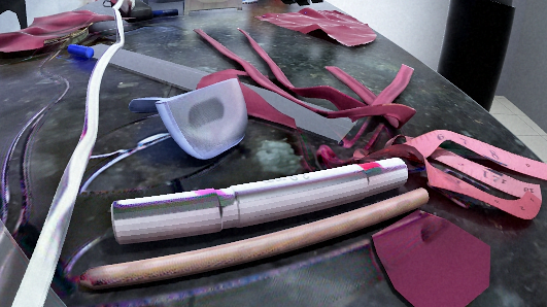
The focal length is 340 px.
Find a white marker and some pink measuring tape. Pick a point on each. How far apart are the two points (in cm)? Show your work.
White marker: at (250, 199), depth ≈ 13.4 cm
Pink measuring tape: at (532, 195), depth ≈ 14.4 cm
Offset in the image plane ≈ 17.7 cm
Depth offset = 14.4 - 13.4 = 1.0 cm
Distance = √(offset in the image plane² + depth offset²) = √(17.7² + 1.0²) = 17.7 cm
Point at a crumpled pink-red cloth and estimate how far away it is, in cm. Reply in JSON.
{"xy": [55, 29], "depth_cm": 43.5}
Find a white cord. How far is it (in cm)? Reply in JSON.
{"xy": [47, 249], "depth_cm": 8.0}
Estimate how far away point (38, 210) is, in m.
0.145
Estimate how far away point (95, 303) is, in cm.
10.5
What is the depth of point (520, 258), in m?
0.110
